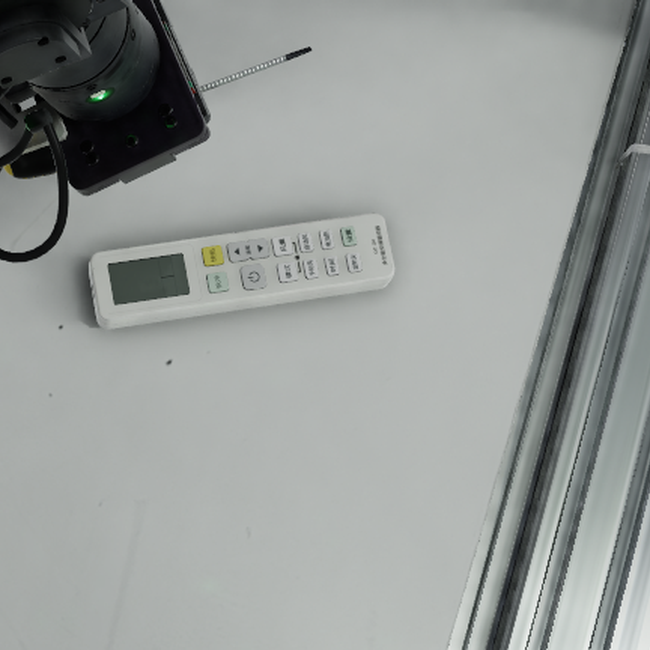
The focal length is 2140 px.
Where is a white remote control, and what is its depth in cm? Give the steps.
Location: (333, 250)
Edge pixels: (91, 292), (390, 249)
Size in pixels = √((390 − 91)² + (292 − 249)²) = 302 px
True size ≈ 15.1 cm
Distance = focal length × true size ÷ size in pixels = 2140 × 15.1 ÷ 302 = 107.0 cm
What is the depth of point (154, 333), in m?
1.065
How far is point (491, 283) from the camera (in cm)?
109.3
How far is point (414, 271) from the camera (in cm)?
109.0
